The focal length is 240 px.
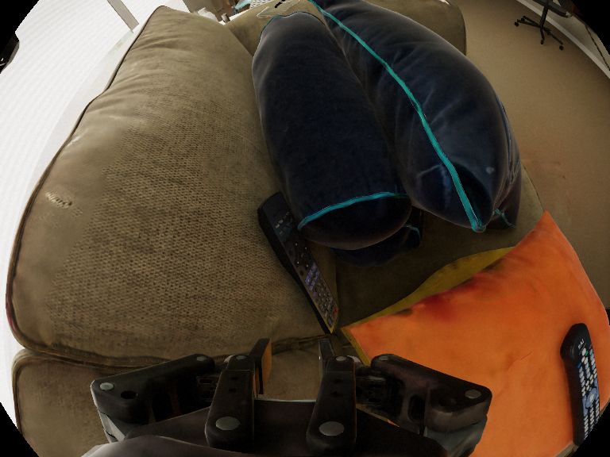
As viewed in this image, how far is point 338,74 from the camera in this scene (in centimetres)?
24.4

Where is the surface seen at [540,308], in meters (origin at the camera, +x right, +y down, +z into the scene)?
(0.258, 0.087, 0.164)

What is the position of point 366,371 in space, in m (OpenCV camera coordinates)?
(0.028, 0.064, 0.093)

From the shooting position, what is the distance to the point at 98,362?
0.418ft

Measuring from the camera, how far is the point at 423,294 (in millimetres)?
330

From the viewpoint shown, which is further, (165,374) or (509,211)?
(509,211)

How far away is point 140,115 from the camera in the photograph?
191 mm

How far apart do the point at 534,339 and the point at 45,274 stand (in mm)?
443

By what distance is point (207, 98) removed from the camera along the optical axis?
247 mm

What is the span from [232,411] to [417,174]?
0.639ft

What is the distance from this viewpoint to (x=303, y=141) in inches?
9.29

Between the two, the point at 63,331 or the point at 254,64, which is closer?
the point at 63,331

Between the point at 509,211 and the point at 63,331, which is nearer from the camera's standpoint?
the point at 63,331

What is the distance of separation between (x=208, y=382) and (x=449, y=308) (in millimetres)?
245

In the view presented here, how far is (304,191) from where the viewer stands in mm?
234

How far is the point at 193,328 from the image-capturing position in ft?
0.61

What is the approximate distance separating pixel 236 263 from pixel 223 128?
150mm
